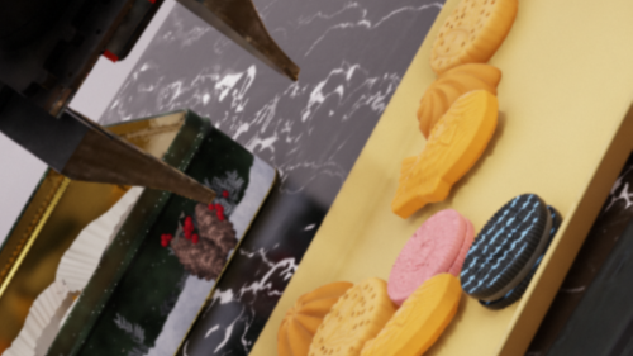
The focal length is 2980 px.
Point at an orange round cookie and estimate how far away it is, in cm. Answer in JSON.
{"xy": [458, 43], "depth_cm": 130.1}
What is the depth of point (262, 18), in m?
1.611
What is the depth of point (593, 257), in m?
1.103
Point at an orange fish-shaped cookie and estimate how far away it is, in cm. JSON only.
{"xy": [471, 122], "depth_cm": 122.8}
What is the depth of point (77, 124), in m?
1.180
